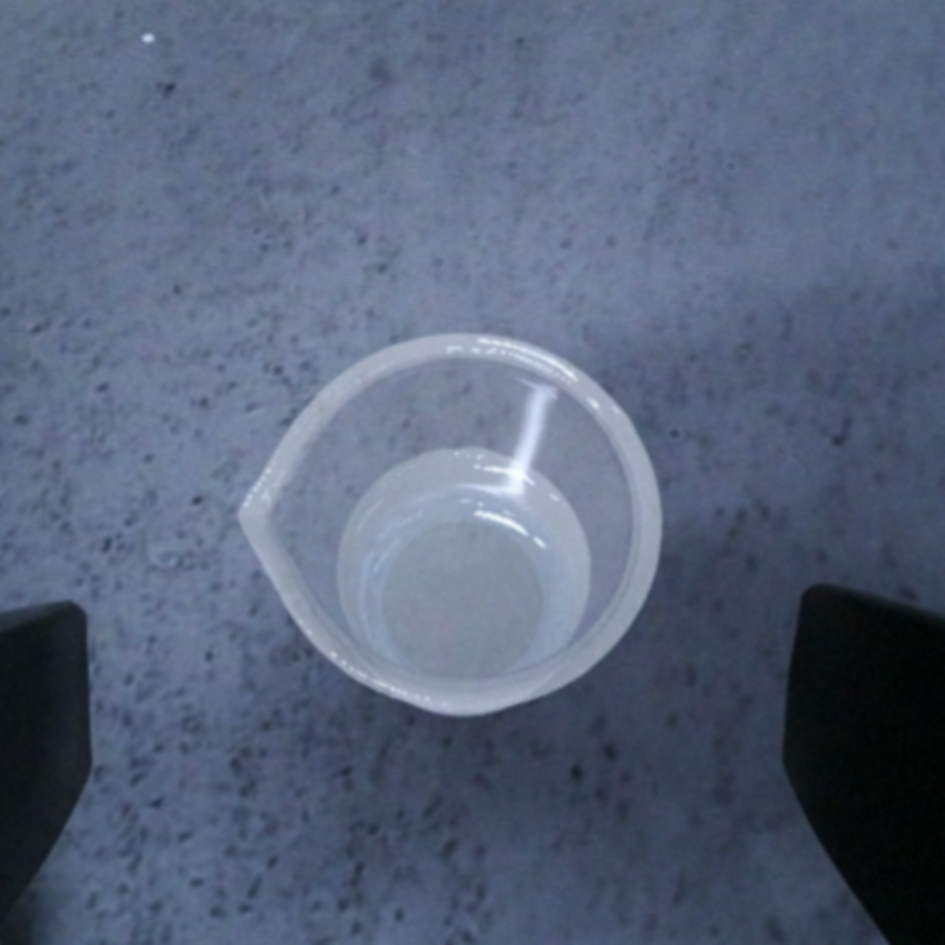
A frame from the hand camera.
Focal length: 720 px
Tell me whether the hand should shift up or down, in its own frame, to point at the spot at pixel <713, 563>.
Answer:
down
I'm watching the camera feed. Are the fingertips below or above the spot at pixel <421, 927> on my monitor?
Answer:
above
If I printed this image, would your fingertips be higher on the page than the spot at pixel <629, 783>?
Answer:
yes
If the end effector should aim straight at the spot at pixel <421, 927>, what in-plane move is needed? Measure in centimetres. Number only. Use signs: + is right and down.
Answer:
(-0.4, 6.5)
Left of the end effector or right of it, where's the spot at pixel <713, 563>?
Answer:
right
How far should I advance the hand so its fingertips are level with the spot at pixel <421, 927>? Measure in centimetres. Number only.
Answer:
3.5
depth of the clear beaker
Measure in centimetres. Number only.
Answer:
12.3
